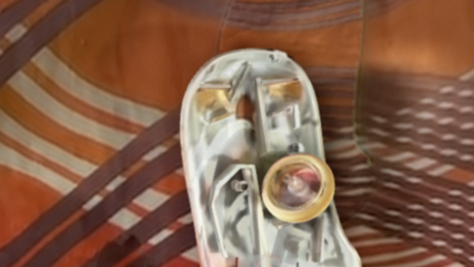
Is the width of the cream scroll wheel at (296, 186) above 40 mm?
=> No
